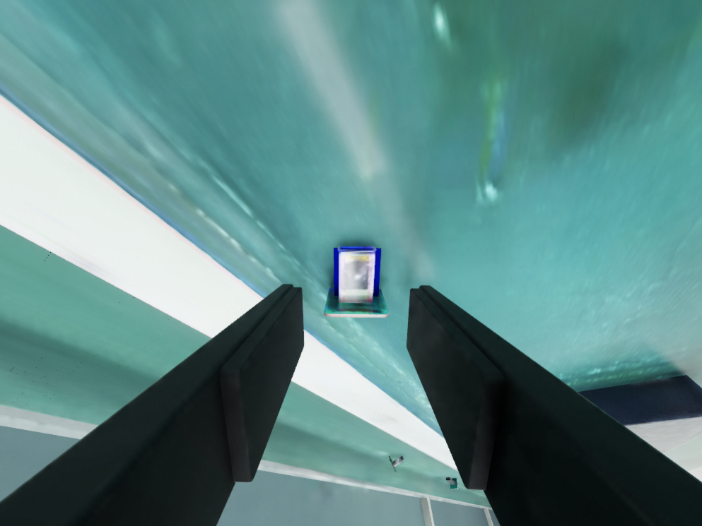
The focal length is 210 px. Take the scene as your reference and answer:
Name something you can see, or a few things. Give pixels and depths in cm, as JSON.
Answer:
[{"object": "white rail", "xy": [28, 196], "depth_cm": 6.1}]

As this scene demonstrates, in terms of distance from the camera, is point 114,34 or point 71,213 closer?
point 114,34

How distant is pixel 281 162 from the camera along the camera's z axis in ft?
0.20

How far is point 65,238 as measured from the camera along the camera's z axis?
2.80 inches

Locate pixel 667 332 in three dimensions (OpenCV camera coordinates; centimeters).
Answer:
(16.6, 3.6, 11.5)

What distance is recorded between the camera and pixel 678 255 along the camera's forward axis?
82 mm

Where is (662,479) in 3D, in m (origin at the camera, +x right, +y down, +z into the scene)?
(0.026, 0.018, 0.019)

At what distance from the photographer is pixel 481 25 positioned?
1.70 inches

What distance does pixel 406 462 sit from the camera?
0.42 meters

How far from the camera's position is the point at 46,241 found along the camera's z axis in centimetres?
7.2

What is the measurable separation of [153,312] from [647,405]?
319 mm

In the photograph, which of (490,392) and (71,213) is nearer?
(490,392)

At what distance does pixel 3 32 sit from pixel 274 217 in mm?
61

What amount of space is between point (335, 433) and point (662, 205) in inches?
13.45

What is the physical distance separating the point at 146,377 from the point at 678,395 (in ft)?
1.26

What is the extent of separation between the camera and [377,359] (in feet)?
0.42

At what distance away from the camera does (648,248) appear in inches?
3.13
